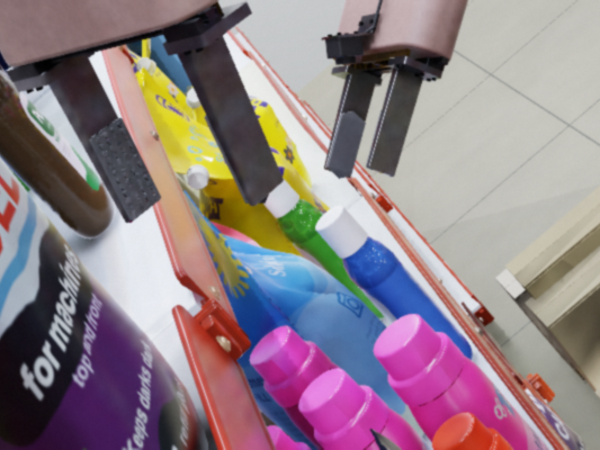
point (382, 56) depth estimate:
1.29 m
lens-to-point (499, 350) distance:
2.57 m
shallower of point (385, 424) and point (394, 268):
point (385, 424)
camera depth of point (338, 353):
1.23 m
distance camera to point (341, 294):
1.27 m
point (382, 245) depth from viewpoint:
1.29 m
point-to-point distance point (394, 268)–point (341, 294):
0.05 m
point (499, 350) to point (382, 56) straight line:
1.36 m
